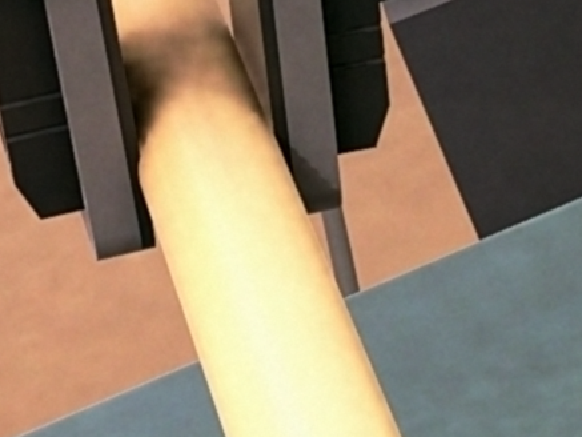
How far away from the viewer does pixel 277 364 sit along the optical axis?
0.332m

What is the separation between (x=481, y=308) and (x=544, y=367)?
0.025 meters

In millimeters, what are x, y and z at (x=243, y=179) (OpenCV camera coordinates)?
(-5, -4, 360)

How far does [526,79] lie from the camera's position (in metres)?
0.763

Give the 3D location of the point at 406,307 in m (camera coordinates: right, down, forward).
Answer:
(0.022, 0.017, 0.666)

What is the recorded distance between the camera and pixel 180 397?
26.34 inches

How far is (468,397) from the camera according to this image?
638mm

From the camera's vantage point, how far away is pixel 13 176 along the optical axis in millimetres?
378

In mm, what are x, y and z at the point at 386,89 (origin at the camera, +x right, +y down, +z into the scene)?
(10, -14, 382)

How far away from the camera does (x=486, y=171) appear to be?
774 millimetres

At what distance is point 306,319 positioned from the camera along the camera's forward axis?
0.338 m

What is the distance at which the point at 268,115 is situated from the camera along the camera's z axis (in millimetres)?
378

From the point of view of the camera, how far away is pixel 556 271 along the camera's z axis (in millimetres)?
658
